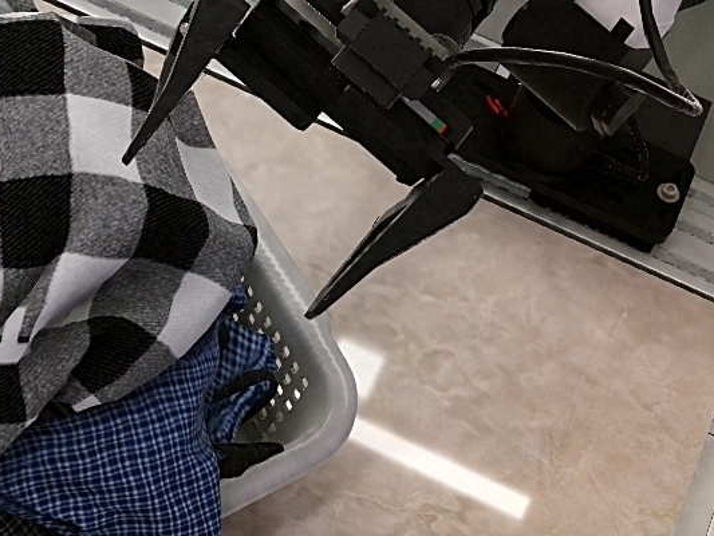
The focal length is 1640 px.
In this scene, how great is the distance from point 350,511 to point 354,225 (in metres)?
0.201

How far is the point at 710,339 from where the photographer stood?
1073 millimetres

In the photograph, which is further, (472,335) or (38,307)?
(472,335)

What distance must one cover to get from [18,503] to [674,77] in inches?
14.67

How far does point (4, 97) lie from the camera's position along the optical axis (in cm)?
77.1

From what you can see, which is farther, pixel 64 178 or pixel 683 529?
pixel 683 529

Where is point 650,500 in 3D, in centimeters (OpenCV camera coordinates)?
(17.9, 14.2, 100.5)

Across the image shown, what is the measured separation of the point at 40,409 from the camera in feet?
2.464

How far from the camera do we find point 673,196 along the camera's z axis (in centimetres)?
109.5

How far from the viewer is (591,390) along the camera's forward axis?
3.407ft

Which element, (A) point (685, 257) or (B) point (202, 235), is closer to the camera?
(B) point (202, 235)

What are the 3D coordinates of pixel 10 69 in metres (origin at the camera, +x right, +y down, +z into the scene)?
(-0.164, -0.094, 0.775)

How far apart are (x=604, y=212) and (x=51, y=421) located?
1.465ft

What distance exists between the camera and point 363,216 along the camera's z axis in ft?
3.537

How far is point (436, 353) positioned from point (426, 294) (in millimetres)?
43

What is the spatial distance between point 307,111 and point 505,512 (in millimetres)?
365

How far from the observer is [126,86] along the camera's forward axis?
0.798 meters

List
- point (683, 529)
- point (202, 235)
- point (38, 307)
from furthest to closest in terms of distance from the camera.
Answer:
point (683, 529)
point (202, 235)
point (38, 307)

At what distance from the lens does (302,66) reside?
0.691 metres

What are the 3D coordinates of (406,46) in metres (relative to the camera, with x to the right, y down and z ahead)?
(0.018, -0.080, 0.590)

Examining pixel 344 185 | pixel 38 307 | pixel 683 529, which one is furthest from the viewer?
pixel 344 185

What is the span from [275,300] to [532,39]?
0.746 feet

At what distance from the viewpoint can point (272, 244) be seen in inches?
36.63
